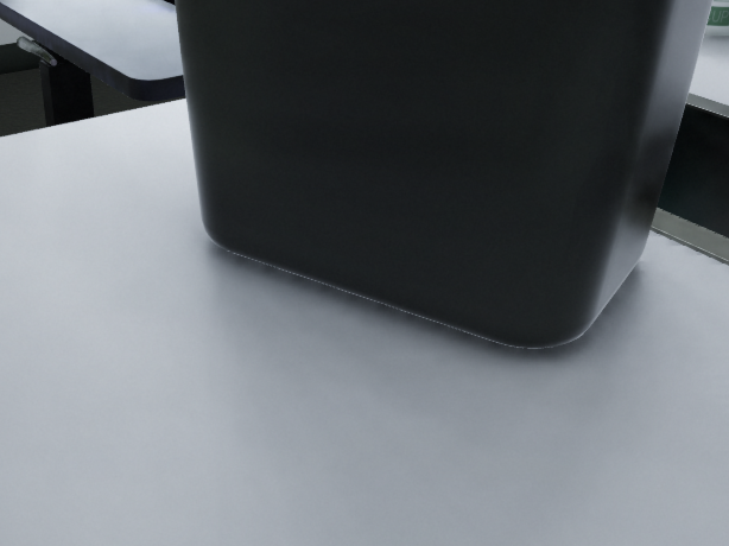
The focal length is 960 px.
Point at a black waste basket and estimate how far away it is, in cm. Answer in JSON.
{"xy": [401, 127], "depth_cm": 30.2}
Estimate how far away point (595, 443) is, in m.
0.278
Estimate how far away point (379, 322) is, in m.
0.334
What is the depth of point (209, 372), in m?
0.306
